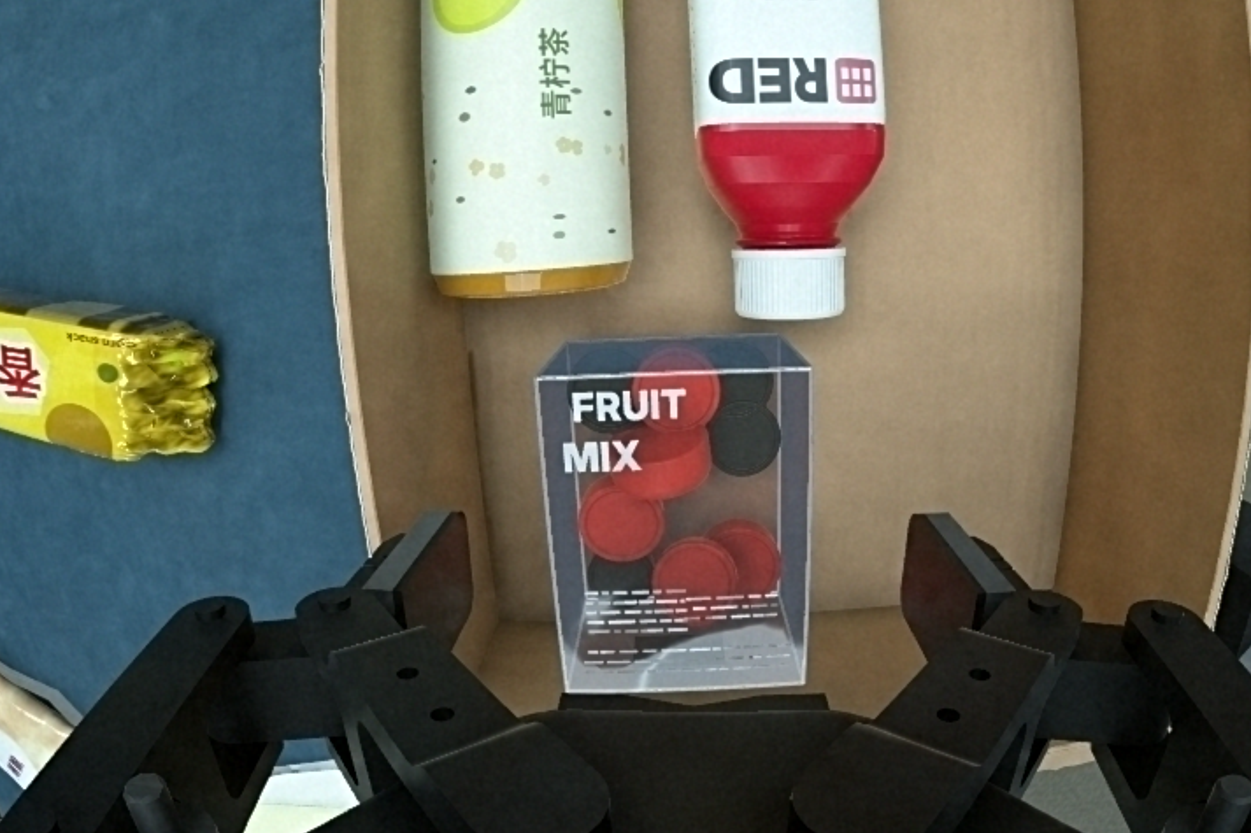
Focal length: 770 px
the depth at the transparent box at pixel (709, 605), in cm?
I'd say 24.1 centimeters.
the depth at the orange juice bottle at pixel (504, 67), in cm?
I'd say 20.5 centimeters.
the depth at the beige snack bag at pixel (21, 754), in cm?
I'd say 32.5 centimeters.
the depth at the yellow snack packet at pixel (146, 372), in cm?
I'd say 26.6 centimeters.
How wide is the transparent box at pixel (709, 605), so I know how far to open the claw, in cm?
About 8.2 centimeters, judging by the image.
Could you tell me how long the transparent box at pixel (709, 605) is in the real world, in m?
It measures roughly 0.120 meters.
